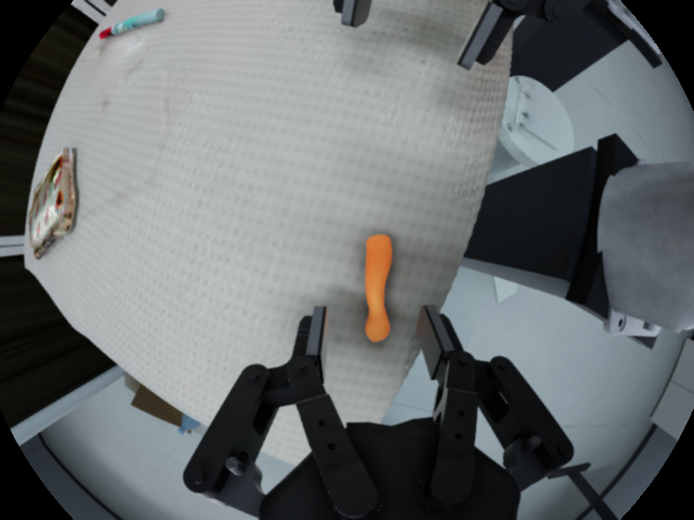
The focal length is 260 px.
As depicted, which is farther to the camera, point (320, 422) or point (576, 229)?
point (576, 229)

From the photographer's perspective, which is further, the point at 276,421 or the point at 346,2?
the point at 276,421

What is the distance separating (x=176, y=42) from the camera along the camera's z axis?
0.162m

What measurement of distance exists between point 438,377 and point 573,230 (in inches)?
7.65

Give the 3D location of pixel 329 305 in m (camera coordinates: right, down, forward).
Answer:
(-0.012, 0.032, 0.178)

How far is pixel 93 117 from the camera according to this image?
172 millimetres

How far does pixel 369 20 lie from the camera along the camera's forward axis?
0.511 ft

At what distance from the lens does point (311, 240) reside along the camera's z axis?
0.175 m

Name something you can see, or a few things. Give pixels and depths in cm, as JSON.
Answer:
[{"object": "shiny package", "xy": [57, 224], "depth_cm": 16.3}]

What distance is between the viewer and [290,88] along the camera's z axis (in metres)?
0.165

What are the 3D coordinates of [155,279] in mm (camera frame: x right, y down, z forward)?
(-166, 17, 183)

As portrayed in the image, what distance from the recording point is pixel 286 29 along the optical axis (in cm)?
15.9

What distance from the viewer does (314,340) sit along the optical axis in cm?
11.3

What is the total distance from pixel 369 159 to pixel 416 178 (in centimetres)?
3.5

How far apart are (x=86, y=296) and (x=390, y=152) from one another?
35.4cm

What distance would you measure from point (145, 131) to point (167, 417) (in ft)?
4.570

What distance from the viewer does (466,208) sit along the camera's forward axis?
0.168 metres

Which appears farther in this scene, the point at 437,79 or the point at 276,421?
the point at 276,421
